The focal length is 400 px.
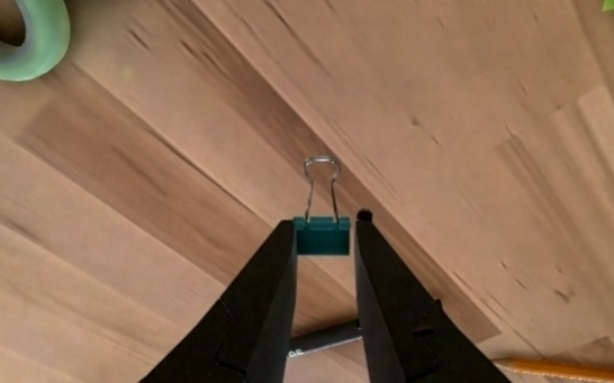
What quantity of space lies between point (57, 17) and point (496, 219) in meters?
0.17

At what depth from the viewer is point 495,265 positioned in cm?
18.4

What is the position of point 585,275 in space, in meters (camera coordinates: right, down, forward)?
(0.135, 0.041, 0.187)

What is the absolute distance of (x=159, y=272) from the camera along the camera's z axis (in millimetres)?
192

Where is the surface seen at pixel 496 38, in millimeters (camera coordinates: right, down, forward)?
(60, -49, 124)

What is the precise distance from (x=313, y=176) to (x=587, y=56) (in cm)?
10.2

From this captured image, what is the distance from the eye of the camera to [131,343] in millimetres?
227

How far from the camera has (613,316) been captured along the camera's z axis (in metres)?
0.20

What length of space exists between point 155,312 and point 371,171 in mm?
138

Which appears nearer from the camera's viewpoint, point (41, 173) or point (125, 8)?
point (125, 8)

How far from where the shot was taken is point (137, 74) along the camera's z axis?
13.4cm

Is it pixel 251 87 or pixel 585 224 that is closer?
pixel 251 87

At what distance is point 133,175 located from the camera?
0.16 m

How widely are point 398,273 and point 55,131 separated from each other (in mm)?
135

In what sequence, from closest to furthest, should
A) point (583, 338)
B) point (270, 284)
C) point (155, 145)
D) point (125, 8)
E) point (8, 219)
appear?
point (270, 284) → point (125, 8) → point (155, 145) → point (8, 219) → point (583, 338)

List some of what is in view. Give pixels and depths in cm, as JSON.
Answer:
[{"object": "orange pencil", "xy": [586, 373], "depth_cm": 22.6}, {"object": "small teal fastener", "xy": [313, 242], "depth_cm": 10.6}]

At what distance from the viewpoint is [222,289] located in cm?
19.8

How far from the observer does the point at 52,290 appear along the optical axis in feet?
0.66
